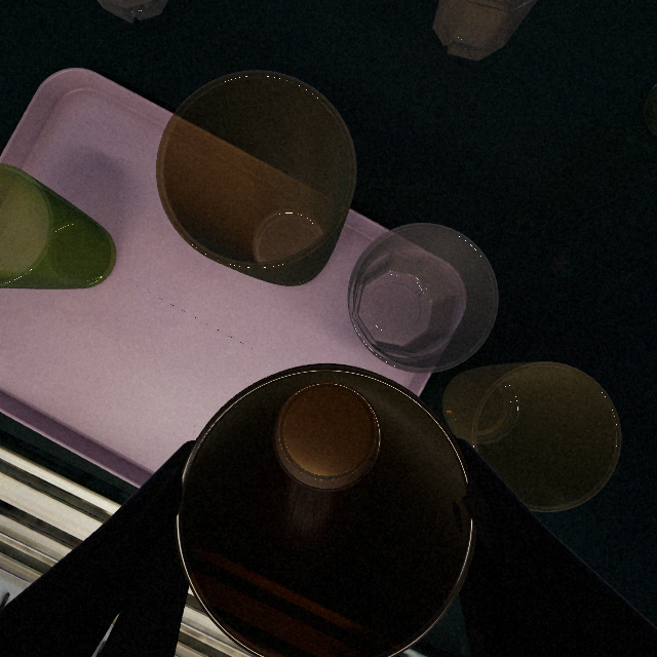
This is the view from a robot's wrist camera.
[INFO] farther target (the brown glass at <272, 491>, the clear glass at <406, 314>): the clear glass
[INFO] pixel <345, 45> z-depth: 11.3 in
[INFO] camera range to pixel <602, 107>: 11.3 in
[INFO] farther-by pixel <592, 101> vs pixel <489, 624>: 8.3 in
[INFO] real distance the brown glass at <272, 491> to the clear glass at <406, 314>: 6.9 in
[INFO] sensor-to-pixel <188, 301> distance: 11.1 in
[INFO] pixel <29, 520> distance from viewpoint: 11.4 in
